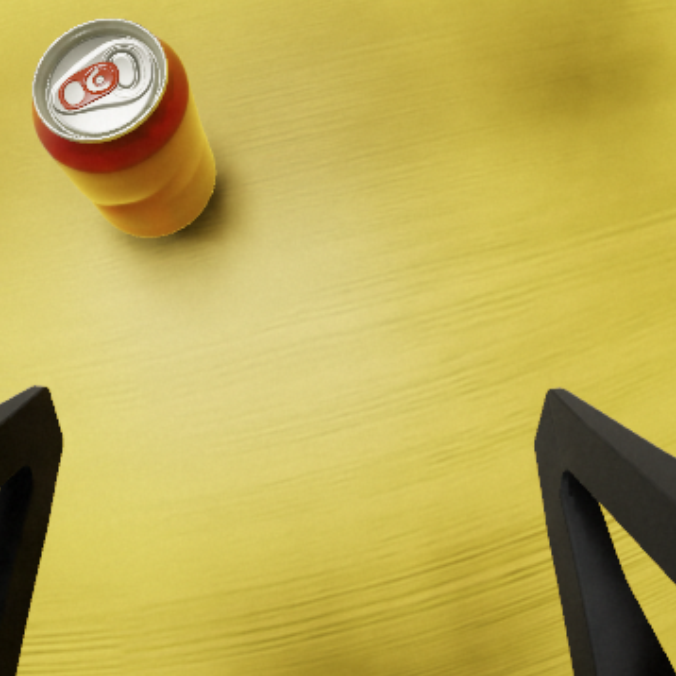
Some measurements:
<question>So how far is the point at 661,216 from the pop can @ 119,146?</question>
<answer>~0.285 m</answer>
<question>If you stretched a string from the point at 480,248 straight to the point at 384,27, how long would it be?</question>
<answer>~0.138 m</answer>
<question>How far is the point at 440,51 located from the point at 574,127?</question>
<answer>~0.087 m</answer>
<question>Estimate the camera's range to the pop can @ 119,146.</question>
<answer>~0.234 m</answer>
